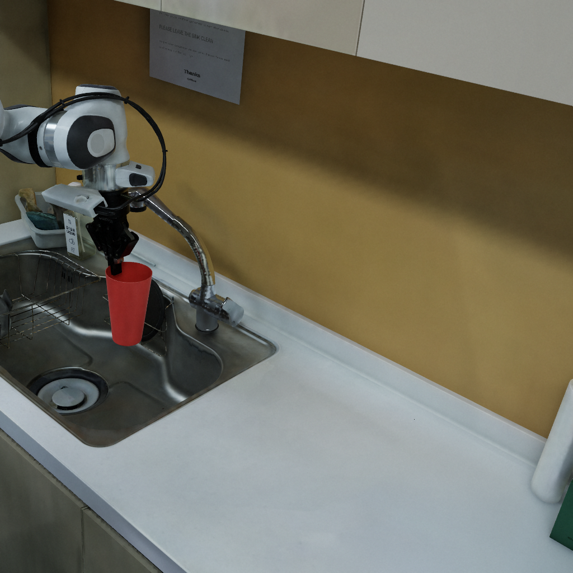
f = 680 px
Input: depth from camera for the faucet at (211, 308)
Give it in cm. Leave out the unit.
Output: 151
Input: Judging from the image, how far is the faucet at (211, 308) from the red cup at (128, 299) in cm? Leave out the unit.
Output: 26
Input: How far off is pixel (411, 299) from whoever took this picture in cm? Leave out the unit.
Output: 133
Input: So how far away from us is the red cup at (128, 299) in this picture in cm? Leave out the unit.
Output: 129
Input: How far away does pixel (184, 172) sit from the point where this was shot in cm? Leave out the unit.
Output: 165
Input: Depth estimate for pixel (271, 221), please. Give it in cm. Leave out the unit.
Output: 151
